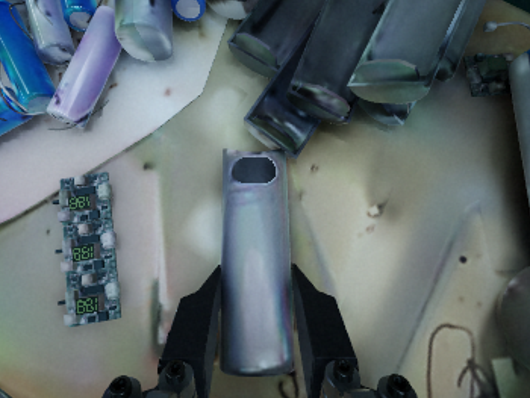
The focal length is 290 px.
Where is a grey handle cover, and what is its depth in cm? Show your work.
Pixel: (261, 326)
Endpoints: (257, 151), (257, 376)
Size in the image = 376 - 151 = 225 px
Actual size ~ 9.6 cm
Distance from the camera = focal length * actual size / size in the image = 290 * 9.6 / 225 = 12.4 cm
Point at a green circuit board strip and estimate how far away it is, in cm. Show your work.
Pixel: (93, 268)
Endpoints: (82, 222), (92, 323)
Size in the image = sqrt((92 - 82)**2 + (323 - 222)**2) = 101 px
Actual size ~ 4.9 cm
Distance from the camera = focal length * actual size / size in the image = 290 * 4.9 / 101 = 14.1 cm
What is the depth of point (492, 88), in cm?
15.9
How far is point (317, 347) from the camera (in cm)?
8.6
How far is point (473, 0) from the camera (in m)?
0.14
